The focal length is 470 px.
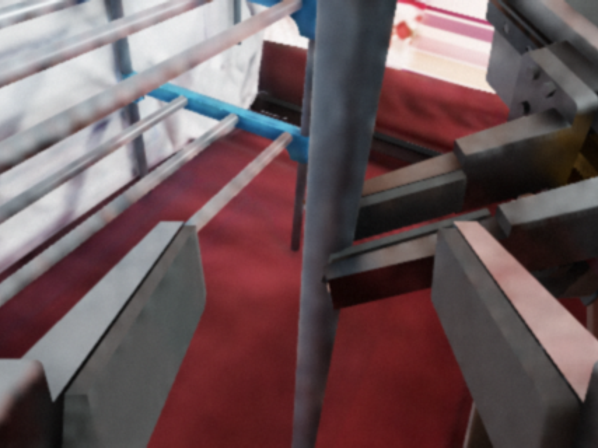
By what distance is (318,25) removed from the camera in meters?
0.074

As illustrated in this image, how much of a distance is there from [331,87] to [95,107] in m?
0.216

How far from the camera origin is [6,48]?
454 millimetres

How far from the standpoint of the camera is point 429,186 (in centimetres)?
12.2

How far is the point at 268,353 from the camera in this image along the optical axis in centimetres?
53.0

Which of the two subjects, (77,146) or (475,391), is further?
(77,146)

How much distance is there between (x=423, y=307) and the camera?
0.607 metres

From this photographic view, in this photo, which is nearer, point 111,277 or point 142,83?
point 111,277

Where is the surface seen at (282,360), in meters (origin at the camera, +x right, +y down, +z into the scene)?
(-0.018, 0.151, 0.525)

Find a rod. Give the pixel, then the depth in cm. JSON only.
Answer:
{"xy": [332, 209], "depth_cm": 10.1}

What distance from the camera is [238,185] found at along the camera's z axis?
450 millimetres

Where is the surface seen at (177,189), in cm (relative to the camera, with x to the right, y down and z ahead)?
(-19.1, -5.4, 75.0)

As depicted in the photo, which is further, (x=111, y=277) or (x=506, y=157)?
(x=506, y=157)

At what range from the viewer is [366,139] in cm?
8.8

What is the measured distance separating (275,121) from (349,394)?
31.0 cm

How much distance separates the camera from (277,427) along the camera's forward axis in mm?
467

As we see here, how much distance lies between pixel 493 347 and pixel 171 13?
394 mm

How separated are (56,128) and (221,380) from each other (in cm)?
33.8
